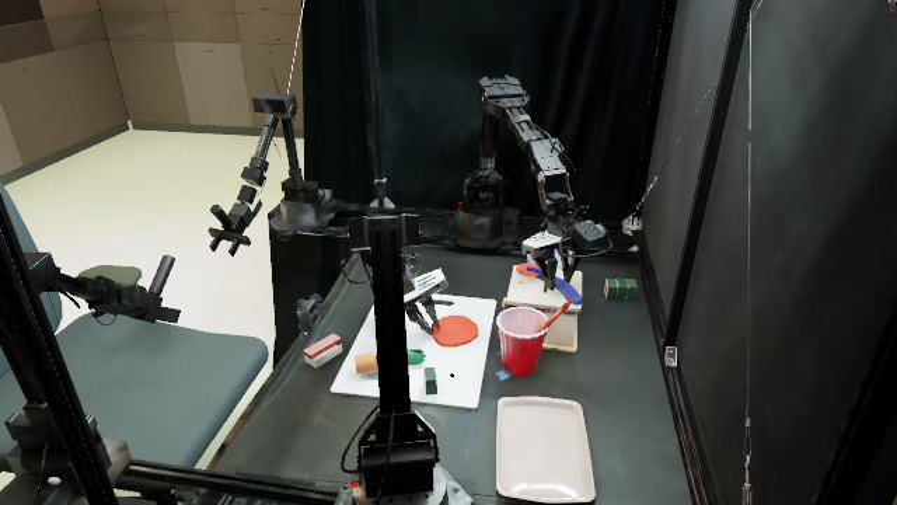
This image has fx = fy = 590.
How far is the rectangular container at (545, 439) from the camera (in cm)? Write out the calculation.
Real size ~ 15.1 cm
Edge pixels: (496, 450), (588, 450)
Apparent size = 588 - 496 = 92 px
Depth = focal length * real size / apparent size = 590 * 15.1 / 92 = 96.8 cm
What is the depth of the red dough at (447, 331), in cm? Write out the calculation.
Real size ~ 10.2 cm
Edge pixels: (431, 335), (477, 326)
Apparent size = sqrt((477 - 431)**2 + (335 - 326)**2) = 47 px
Depth = focal length * real size / apparent size = 590 * 10.2 / 47 = 128.0 cm
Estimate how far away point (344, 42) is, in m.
1.643
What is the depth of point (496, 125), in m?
1.397
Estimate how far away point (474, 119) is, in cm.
170.4
